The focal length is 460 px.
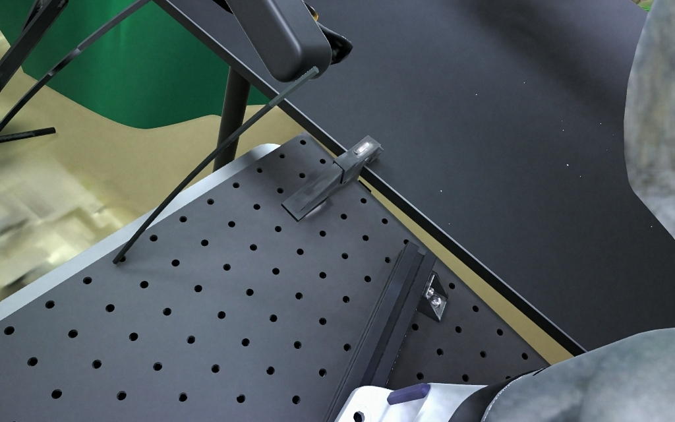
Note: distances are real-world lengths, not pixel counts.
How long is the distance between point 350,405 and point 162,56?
3.296ft

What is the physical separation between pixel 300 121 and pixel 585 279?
35.0cm

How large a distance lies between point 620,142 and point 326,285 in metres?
0.473

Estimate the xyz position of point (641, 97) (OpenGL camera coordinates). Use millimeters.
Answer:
(47, 17, -72)

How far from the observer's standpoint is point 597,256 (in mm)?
514

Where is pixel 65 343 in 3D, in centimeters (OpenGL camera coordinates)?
(-20.1, -9.8, -34.3)

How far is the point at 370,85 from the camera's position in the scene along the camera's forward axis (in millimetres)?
559

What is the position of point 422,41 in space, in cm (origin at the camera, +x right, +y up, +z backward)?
(11.4, 22.9, -62.8)

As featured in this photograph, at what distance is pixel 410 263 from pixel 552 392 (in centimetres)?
24.3

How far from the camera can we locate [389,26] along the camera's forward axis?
2.054 feet

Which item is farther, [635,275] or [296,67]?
[635,275]

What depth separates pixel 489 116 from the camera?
58.6cm

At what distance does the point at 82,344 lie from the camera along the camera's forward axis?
34.6 cm

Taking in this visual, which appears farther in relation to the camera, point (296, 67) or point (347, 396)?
point (347, 396)

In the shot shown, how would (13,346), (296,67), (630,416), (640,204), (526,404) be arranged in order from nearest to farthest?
(630,416), (526,404), (296,67), (13,346), (640,204)

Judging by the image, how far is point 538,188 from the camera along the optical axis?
0.543 meters

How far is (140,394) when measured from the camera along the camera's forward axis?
0.339 metres

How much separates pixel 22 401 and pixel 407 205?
36.2cm

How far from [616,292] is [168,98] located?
1082 millimetres

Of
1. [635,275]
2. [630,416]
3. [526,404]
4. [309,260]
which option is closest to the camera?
[630,416]

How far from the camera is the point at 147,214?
425 mm

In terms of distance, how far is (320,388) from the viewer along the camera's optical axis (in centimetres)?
37.1

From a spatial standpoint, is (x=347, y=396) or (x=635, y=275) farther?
(x=635, y=275)
